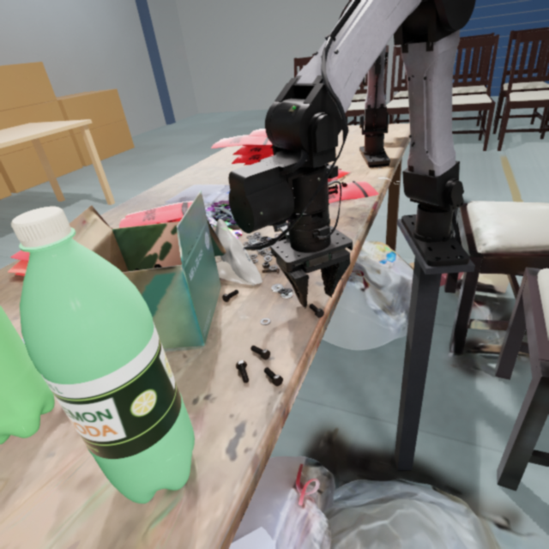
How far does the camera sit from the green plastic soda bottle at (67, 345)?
0.242 m
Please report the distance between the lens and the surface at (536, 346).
0.881 m
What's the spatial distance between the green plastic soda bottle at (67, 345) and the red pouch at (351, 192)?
0.851 m
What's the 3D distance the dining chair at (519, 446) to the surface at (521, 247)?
0.623 m
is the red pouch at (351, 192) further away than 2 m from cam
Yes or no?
No
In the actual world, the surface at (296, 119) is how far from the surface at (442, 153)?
0.301 m
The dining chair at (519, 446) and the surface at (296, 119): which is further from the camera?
The dining chair at (519, 446)
